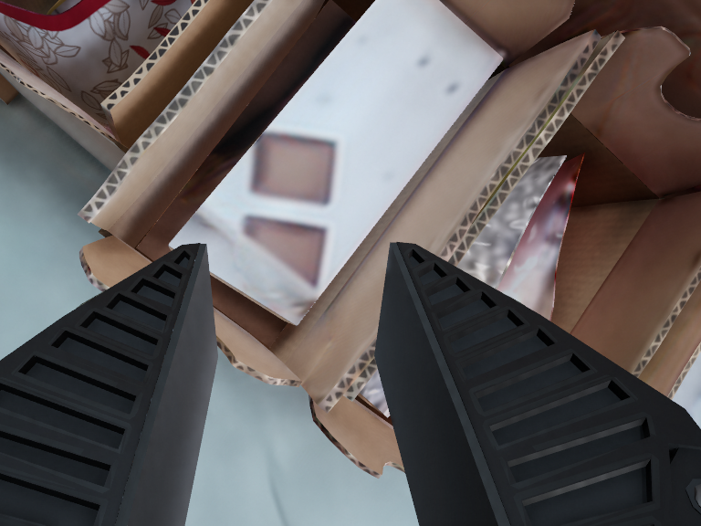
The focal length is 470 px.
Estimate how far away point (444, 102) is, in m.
0.244
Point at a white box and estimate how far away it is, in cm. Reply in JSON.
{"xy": [337, 199], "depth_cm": 23.0}
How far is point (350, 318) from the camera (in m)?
0.210
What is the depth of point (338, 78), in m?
0.233
